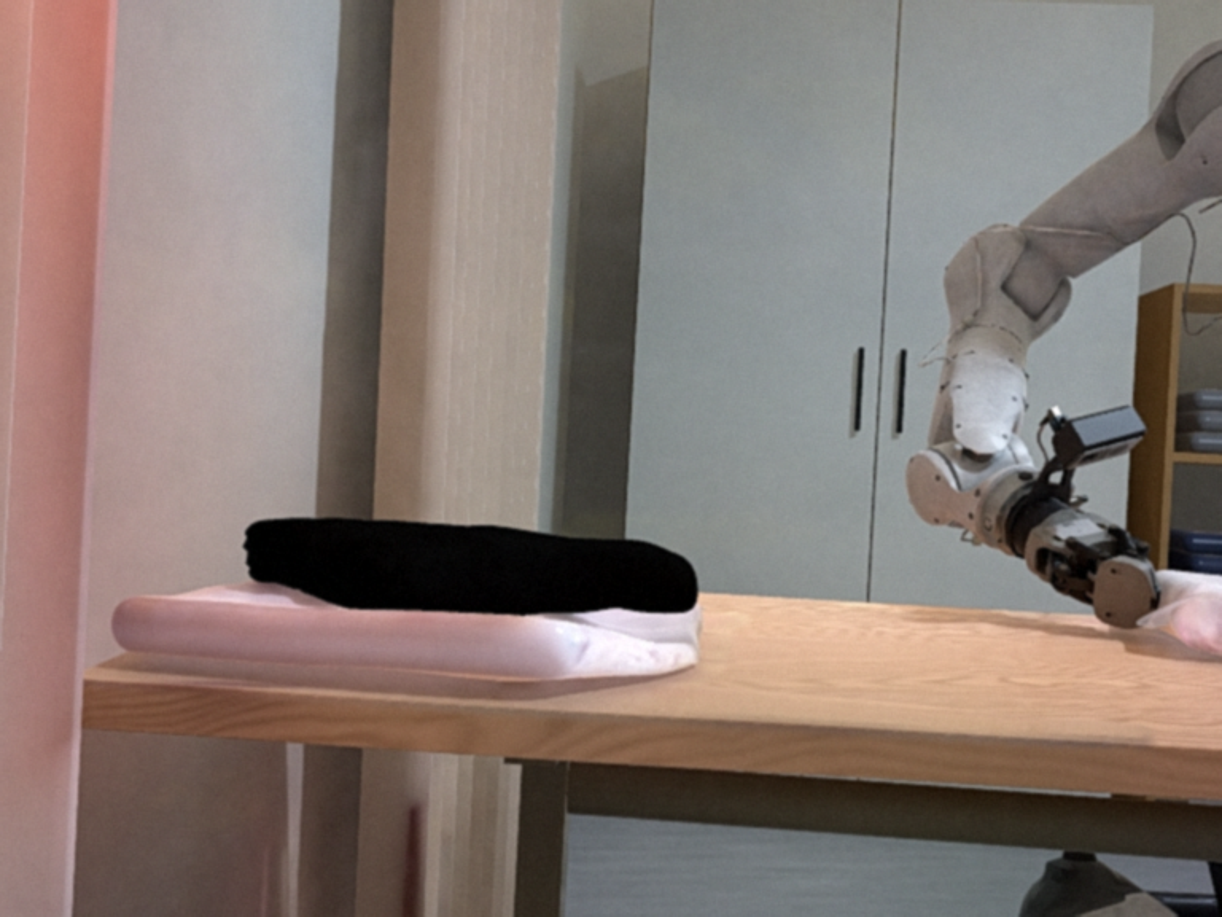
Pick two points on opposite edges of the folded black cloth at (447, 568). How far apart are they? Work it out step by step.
Real size ≈ 27.9 cm
Edge pixels: (246, 558), (696, 581)
Apparent size = √((696 − 246)² + (581 − 558)²) = 451 px
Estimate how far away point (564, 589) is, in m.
0.735
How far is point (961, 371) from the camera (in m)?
1.276
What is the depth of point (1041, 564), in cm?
111.4
